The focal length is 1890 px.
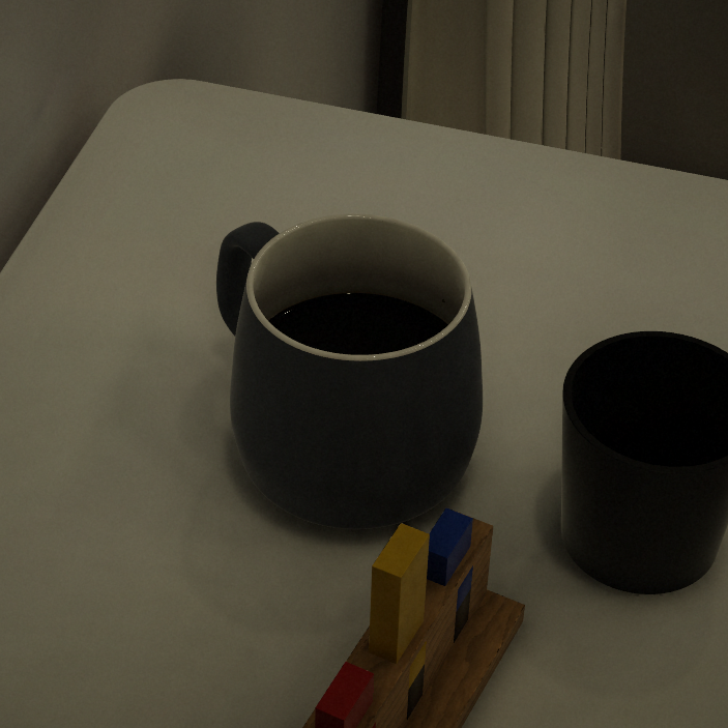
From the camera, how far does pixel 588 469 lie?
25.40 inches

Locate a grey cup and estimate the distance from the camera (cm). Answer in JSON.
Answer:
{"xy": [376, 337], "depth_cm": 70.7}

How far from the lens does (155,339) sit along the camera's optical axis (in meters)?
0.771

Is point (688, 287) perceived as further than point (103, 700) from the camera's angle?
Yes

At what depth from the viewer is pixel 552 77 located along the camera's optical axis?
4.810ft

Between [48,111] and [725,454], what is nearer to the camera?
[725,454]

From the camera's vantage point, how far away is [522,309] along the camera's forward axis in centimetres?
79.0

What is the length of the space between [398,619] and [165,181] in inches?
12.82

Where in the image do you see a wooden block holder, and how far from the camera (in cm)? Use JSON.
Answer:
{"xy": [450, 620], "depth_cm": 63.0}

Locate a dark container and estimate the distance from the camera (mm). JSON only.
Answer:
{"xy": [645, 399], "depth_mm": 692}

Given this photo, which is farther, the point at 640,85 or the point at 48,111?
the point at 640,85

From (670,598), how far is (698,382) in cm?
7.8

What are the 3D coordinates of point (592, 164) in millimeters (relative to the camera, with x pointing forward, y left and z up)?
(863, -104, 91)

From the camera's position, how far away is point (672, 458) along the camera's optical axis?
0.706 meters

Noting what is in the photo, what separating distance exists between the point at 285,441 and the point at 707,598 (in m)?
0.162

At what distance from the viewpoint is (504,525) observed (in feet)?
2.302

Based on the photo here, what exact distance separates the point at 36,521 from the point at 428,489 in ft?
0.477

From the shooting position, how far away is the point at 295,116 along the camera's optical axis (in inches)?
34.82

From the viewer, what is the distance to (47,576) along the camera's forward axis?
679 millimetres

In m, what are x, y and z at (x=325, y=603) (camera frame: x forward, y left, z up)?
(0.673, 0.014, -0.085)
